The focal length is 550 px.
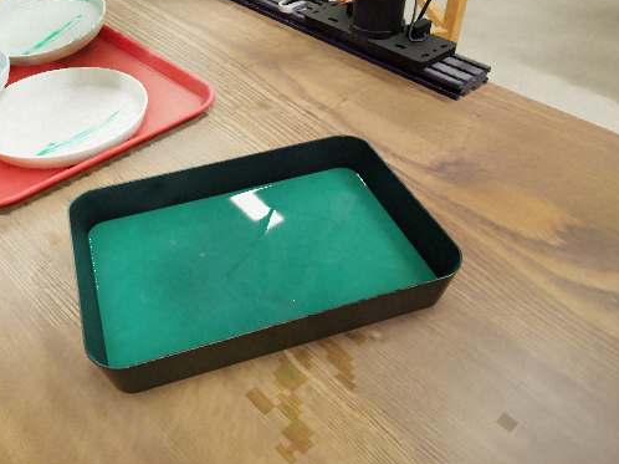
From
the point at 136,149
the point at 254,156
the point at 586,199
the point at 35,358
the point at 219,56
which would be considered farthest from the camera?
the point at 219,56

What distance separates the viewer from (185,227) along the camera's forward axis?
464mm

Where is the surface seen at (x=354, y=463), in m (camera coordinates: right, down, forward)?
(0.026, 0.139, 0.336)

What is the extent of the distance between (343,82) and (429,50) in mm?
104

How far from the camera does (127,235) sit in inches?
17.85

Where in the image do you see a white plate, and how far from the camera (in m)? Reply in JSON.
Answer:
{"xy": [64, 120], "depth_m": 0.590}

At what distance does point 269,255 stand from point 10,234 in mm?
234

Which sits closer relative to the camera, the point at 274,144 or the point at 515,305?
the point at 515,305

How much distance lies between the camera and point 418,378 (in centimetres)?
38.1

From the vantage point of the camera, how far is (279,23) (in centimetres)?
79.7

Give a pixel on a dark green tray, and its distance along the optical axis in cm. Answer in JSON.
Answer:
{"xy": [213, 246], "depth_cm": 44.8}

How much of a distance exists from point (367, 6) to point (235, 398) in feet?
1.636

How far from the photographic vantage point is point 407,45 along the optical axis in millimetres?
678

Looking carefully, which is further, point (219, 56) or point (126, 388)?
point (219, 56)

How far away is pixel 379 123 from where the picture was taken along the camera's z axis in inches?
24.00

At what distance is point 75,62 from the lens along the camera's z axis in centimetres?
69.6

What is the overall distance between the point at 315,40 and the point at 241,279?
45.0cm

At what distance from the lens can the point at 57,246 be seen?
457 mm

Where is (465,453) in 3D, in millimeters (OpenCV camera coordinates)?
(93, 134, 345)
